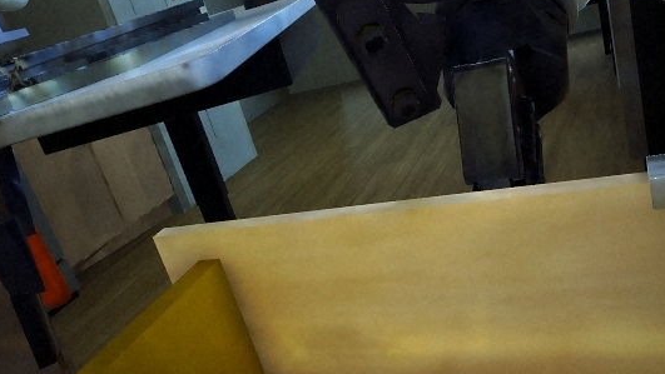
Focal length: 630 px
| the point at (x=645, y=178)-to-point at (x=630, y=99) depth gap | 1.796 m. |
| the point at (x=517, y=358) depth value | 0.270 m. |
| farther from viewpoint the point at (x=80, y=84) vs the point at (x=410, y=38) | The point at (x=80, y=84). |
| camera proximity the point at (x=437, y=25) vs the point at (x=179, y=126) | The point at (x=437, y=25). |
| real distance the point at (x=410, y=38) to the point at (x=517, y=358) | 0.220 m. |
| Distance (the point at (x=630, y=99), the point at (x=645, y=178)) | 2.005 m. |
